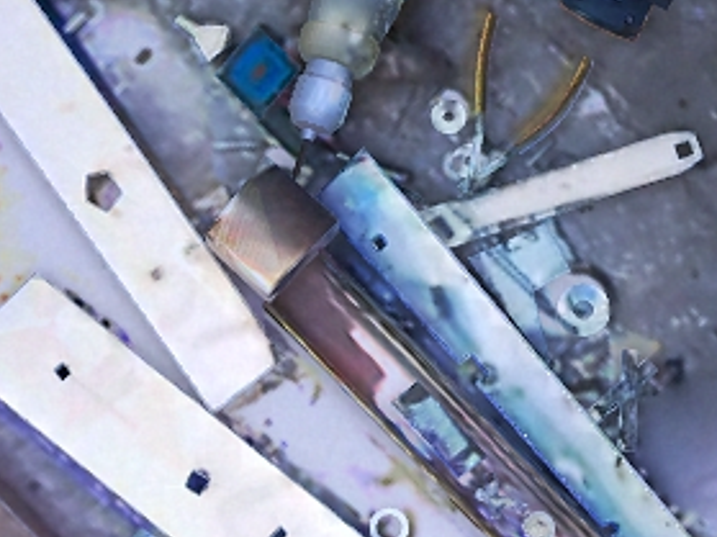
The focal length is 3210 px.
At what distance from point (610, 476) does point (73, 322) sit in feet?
1.241

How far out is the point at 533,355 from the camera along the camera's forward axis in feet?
7.133

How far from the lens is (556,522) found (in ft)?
7.109

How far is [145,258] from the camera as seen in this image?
219.5cm

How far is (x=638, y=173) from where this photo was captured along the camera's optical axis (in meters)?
2.205

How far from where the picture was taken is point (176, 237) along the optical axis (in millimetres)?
2197

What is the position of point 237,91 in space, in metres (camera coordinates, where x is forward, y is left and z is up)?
(2.221, 0.083, 0.122)

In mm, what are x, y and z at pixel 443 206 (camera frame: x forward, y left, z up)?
(2203, -58, 42)

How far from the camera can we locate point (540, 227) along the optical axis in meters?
2.201

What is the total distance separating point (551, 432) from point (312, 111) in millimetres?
270

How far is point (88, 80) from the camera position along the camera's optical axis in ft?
7.270

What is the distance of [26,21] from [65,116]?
2.87 inches

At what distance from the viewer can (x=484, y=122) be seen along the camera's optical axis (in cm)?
220.8

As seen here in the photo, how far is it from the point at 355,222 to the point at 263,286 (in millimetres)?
85
